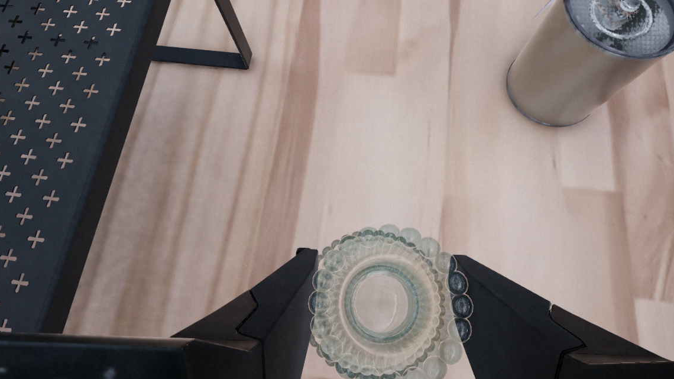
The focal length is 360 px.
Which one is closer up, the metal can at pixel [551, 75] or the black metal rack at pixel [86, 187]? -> The black metal rack
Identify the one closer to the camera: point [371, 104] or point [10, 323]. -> Point [10, 323]
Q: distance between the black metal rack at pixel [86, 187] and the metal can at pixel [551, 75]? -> 282 mm
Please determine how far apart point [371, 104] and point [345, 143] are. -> 42 mm
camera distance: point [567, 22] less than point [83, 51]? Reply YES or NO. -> NO
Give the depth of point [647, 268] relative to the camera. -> 256 mm
